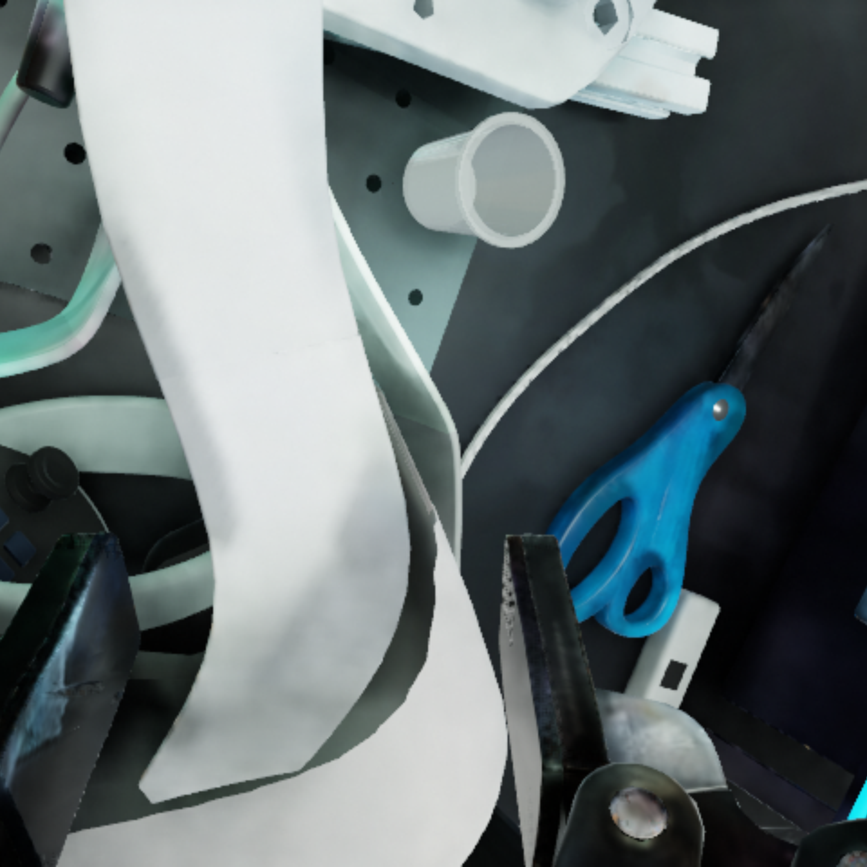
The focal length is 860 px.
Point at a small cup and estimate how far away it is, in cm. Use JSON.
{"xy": [522, 174], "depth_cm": 24.4}
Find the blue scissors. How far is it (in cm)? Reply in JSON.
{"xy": [674, 479], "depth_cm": 34.4}
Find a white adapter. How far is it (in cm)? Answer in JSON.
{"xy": [674, 645], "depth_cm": 36.1}
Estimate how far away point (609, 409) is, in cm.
33.3
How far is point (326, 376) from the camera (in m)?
0.127
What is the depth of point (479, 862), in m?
0.265
